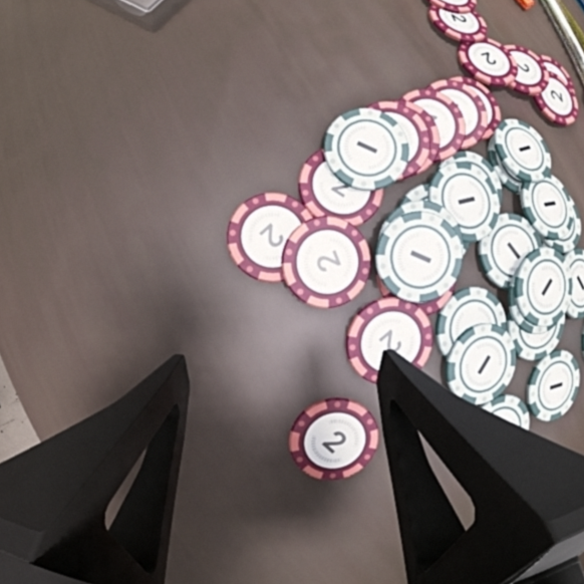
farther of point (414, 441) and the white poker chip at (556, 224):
white poker chip at (556, 224)
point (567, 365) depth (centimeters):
18
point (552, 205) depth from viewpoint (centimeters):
17
